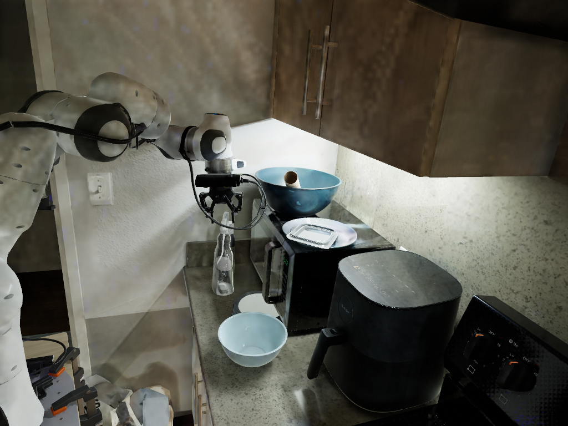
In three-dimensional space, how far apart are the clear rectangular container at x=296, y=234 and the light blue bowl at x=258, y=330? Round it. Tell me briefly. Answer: approx 12 in
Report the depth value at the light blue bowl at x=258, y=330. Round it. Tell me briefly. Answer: Approximately 43 in.
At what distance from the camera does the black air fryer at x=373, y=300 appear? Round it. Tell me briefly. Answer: 32 in from the camera.
